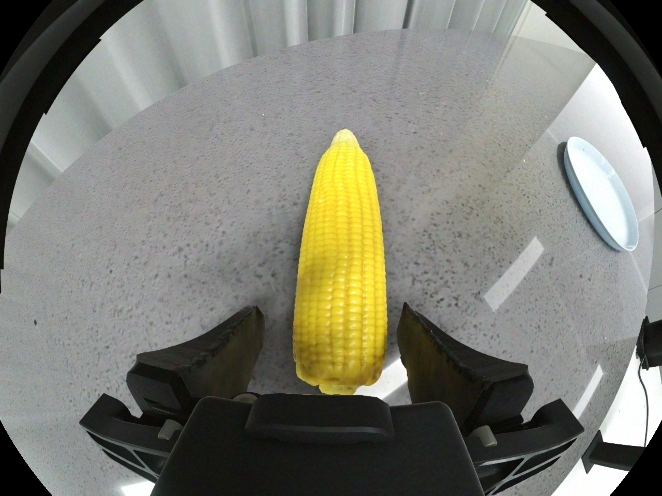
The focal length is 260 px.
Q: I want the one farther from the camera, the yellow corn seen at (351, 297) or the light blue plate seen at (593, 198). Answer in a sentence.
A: Between the yellow corn seen at (351, 297) and the light blue plate seen at (593, 198), the greater distance from the camera belongs to the light blue plate.
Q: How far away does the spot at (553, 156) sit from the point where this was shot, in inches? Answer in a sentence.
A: From the viewpoint of this photo, the spot at (553, 156) is 8.5 in away.
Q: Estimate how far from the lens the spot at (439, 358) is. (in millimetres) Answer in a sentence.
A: The camera sees the spot at (439, 358) at a depth of 73 mm.
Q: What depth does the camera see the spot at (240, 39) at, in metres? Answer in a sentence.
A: The estimated depth of the spot at (240, 39) from the camera is 0.247 m.
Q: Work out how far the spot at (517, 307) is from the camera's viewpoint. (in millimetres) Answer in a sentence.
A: The spot at (517, 307) sits 151 mm from the camera.
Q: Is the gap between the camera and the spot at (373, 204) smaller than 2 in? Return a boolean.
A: False
